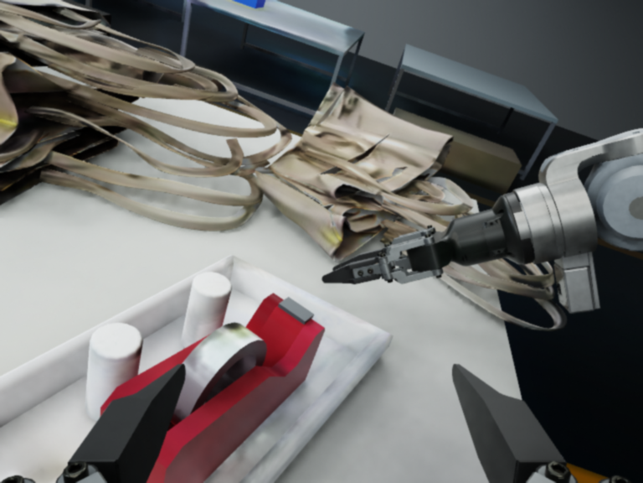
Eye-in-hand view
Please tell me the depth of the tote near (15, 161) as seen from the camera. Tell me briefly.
It's about 22.2 in away.
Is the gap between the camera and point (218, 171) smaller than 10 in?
no
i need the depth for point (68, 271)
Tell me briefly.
19.5 in, roughly.
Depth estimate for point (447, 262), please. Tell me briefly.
17.2 in, roughly.
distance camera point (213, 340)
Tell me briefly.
Estimated at 13.0 in.
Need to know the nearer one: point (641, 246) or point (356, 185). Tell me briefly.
Point (641, 246) sits closer.
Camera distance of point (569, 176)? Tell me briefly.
About 16.4 in.
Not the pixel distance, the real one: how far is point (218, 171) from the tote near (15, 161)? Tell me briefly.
Close to 9.8 in.
